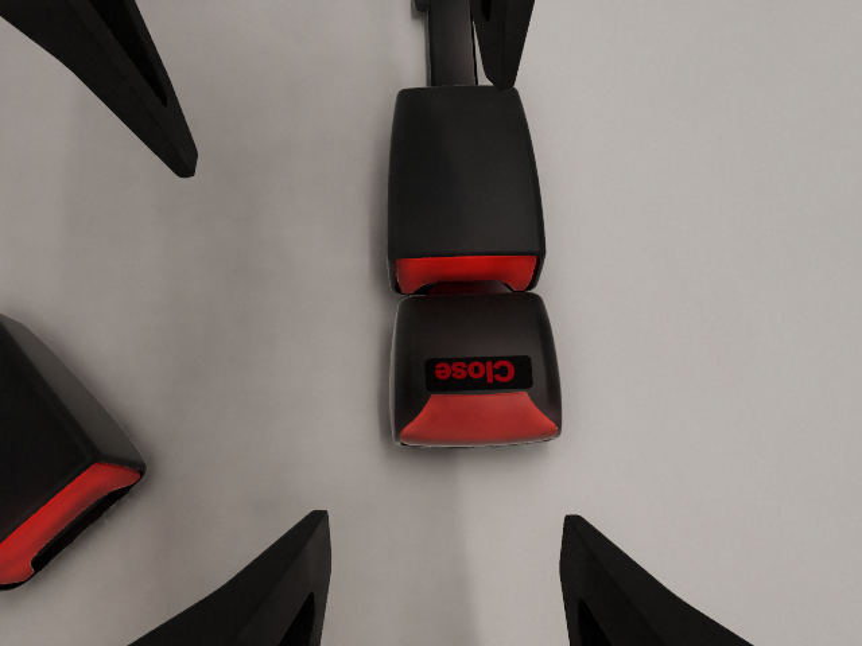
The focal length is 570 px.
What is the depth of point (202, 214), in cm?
21.2
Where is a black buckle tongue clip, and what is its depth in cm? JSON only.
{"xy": [488, 373], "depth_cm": 16.0}
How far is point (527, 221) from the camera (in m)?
0.173
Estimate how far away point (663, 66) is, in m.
0.231
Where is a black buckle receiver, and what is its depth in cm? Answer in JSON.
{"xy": [482, 159], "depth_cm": 18.2}
